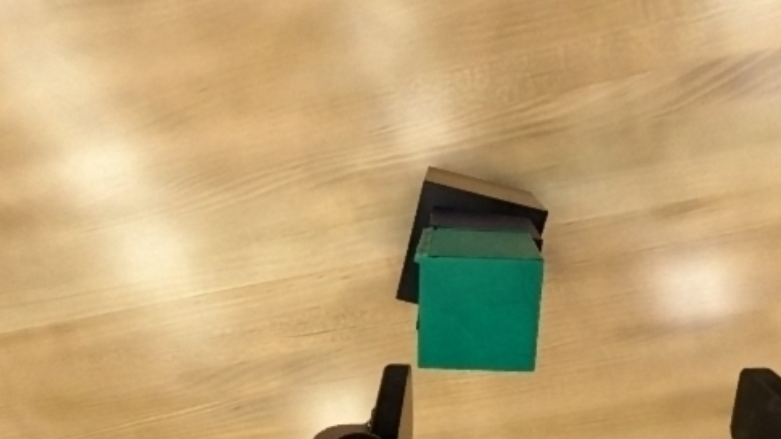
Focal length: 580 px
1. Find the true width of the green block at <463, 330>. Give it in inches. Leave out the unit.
1.7
